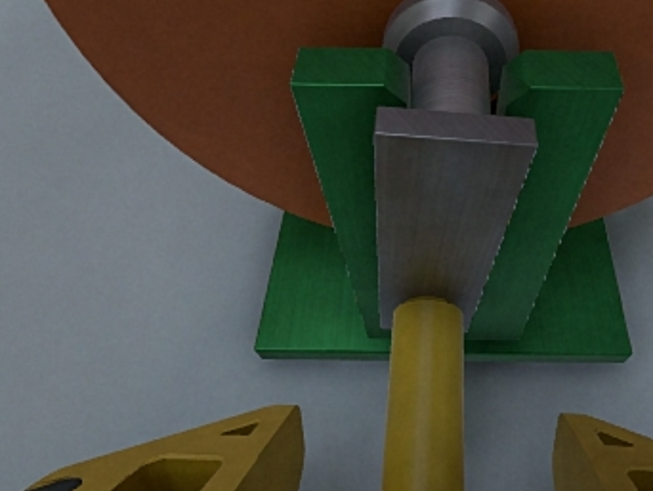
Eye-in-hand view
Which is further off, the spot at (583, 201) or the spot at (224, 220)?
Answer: The spot at (224, 220).
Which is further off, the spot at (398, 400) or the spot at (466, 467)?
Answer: The spot at (466, 467).
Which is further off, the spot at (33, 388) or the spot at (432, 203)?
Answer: The spot at (33, 388).
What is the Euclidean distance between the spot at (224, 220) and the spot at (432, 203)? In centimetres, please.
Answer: 12.8 cm.
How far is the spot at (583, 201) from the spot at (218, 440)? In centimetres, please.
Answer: 9.1 cm.
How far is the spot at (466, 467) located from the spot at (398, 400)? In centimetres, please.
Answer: 6.0 cm.
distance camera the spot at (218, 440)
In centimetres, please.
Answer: 7.9 cm.
